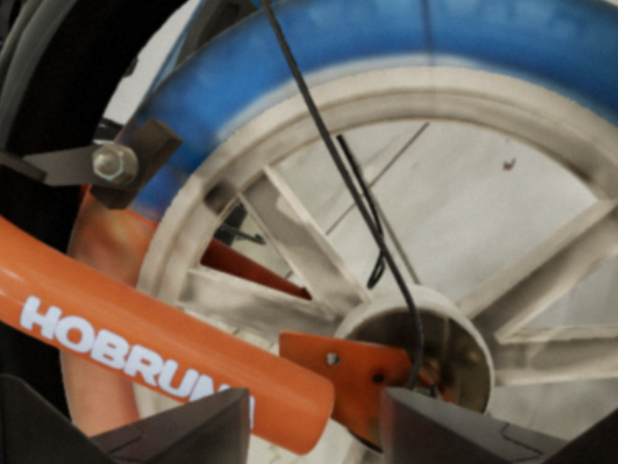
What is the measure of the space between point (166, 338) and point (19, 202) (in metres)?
0.11

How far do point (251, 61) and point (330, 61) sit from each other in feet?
0.08

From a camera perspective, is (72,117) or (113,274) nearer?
(113,274)

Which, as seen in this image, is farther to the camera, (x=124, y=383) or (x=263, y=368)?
(x=124, y=383)

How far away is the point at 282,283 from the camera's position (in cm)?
22.2

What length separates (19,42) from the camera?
0.15 meters

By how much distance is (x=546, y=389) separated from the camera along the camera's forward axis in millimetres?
254

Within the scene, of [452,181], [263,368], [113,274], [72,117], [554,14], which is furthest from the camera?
[452,181]

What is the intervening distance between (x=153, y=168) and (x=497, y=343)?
131 millimetres

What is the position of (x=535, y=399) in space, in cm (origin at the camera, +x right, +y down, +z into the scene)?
(11.9, 8.8, 25.6)

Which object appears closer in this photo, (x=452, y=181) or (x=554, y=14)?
(x=554, y=14)

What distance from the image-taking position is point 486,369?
15.9 cm

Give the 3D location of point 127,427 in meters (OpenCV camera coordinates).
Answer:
(-0.024, 0.026, 0.064)

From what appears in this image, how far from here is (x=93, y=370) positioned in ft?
0.60

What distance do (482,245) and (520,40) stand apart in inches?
7.44

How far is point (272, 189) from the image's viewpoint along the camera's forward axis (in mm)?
181

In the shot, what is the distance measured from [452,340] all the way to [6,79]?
160 millimetres

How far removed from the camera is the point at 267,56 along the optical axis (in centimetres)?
16.4

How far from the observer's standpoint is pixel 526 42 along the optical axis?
15.5 cm

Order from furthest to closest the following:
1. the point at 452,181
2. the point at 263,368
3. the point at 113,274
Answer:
the point at 452,181, the point at 113,274, the point at 263,368

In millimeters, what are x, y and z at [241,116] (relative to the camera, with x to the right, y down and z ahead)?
(-23, -39, 169)

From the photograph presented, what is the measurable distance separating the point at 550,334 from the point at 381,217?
0.25m

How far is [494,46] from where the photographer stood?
156 mm
